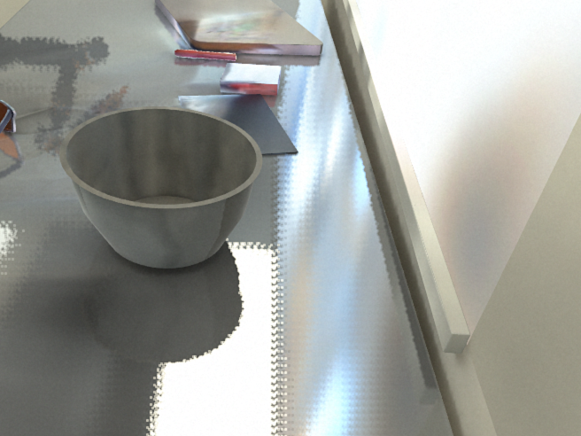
The depth of the grey round container @ (184, 192) is 765 millimeters.
Edge to edge, the grey round container @ (184, 192) spans about 218 millimeters.
